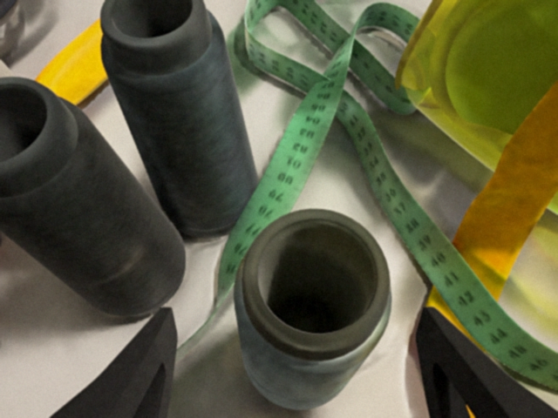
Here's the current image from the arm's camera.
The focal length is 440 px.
> depth of the black thread cone at pixel (75, 184)
117 mm
> How much extra depth does the green tape measure at pixel (389, 186) have over the spot at pixel (93, 179)?
98 mm
> Of the two, the spot at pixel (513, 228) and the dark teal thread cone at pixel (189, 81), which one is farther back?
the spot at pixel (513, 228)
